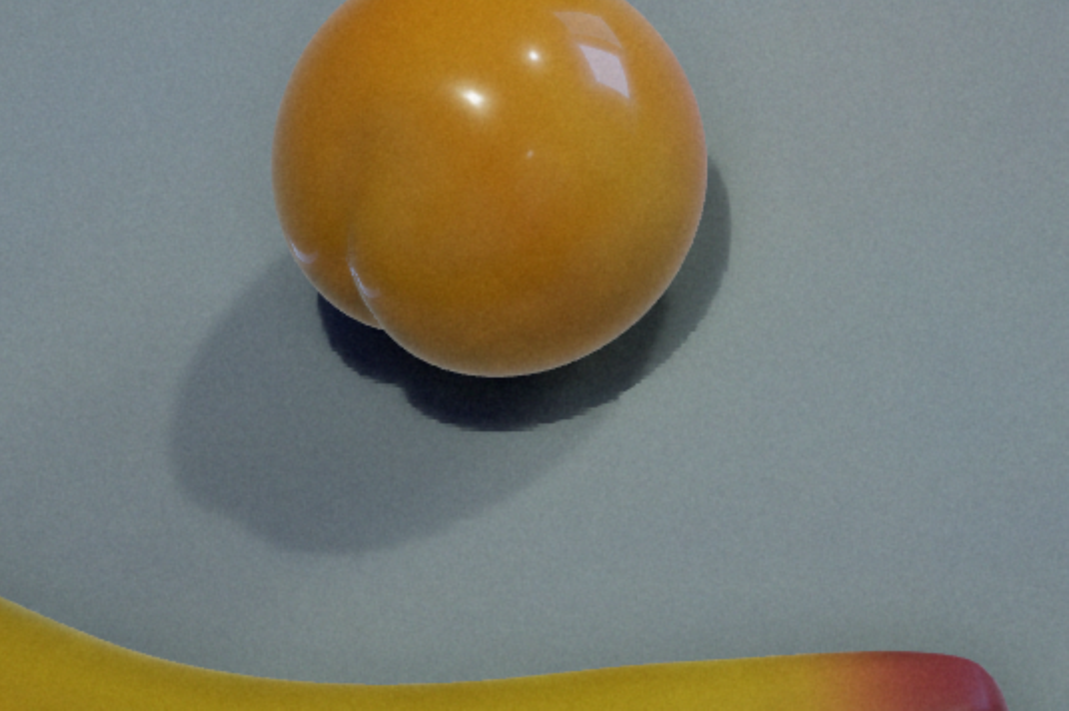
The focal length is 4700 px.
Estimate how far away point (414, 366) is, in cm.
67.6
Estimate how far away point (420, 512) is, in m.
0.659
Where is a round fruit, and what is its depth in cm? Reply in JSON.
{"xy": [474, 76], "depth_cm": 63.5}
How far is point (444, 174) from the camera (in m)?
0.633
